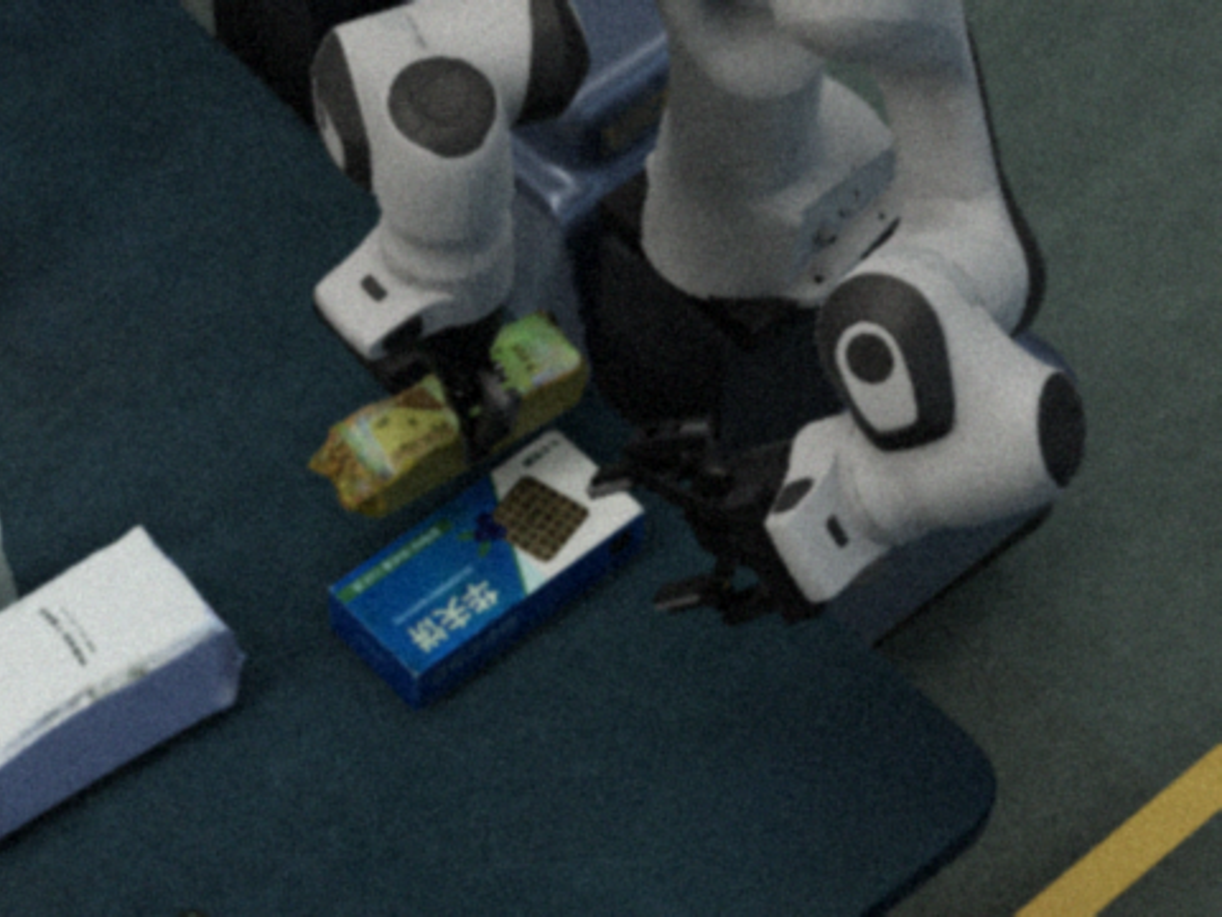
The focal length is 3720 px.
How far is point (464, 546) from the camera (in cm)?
261.5
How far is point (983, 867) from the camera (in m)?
3.359
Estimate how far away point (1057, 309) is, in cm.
373.1
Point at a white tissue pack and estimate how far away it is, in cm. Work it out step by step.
Position in the image: (105, 681)
Edge pixels: (8, 606), (106, 773)
Span in the image = √((106 - 8)² + (773 - 606)²) = 194 px
Real span ≈ 13.5 cm
Distance from the camera = focal length · real span / span in the image = 3720 · 13.5 / 194 = 258.9 cm
